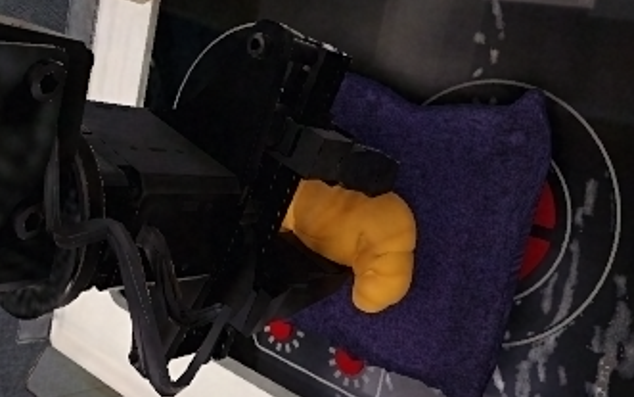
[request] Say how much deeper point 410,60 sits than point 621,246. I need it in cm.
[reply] Approx. 4.5 cm.
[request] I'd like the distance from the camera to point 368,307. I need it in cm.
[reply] Approx. 19.8 cm.
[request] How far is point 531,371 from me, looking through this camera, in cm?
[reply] Approx. 19.4 cm.
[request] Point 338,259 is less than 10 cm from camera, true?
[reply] No.
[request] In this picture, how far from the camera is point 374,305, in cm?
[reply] Approx. 19.7 cm.
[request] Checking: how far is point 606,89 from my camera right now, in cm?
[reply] Approx. 18.0 cm.
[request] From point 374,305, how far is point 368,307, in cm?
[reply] Approx. 0.2 cm.
